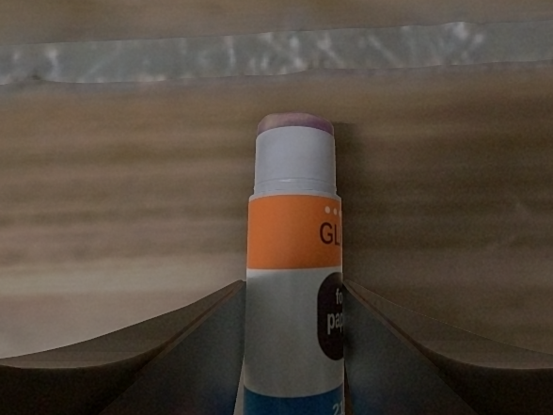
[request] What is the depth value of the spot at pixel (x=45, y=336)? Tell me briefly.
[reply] About 13.5 cm.
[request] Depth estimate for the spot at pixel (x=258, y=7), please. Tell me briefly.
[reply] That's 15.4 cm.
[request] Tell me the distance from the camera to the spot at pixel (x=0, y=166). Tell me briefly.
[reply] About 14.8 cm from the camera.
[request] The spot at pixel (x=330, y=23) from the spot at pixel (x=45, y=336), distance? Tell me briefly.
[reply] That's roughly 15.0 cm.
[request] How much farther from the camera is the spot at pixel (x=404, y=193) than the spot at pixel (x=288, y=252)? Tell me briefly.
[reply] I'd say 3.6 cm.
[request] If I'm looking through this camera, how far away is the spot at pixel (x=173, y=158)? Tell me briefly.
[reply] 14.5 cm, roughly.
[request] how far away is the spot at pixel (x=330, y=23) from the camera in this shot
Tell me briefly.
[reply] I'd say 15.1 cm.
